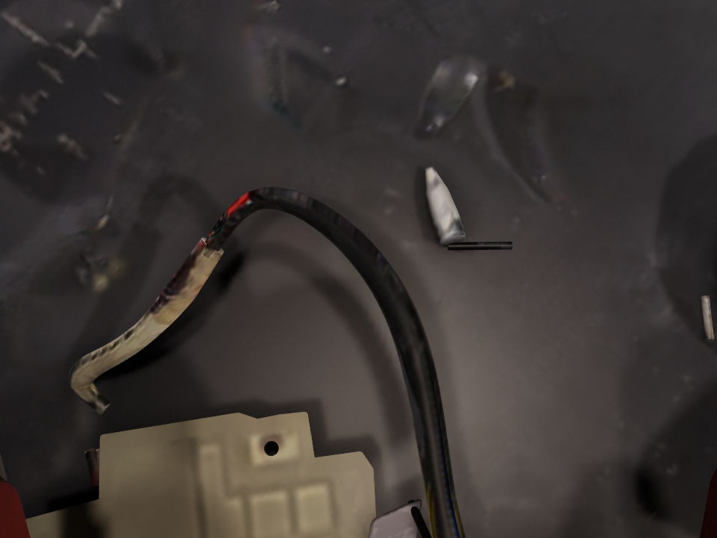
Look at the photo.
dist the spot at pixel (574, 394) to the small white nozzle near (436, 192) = 63mm.
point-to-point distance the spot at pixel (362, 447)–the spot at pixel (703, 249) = 104mm.
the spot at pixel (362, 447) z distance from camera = 213mm.
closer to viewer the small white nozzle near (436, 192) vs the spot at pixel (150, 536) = The spot at pixel (150, 536).
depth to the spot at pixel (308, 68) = 238mm.
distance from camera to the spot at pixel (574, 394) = 216mm.
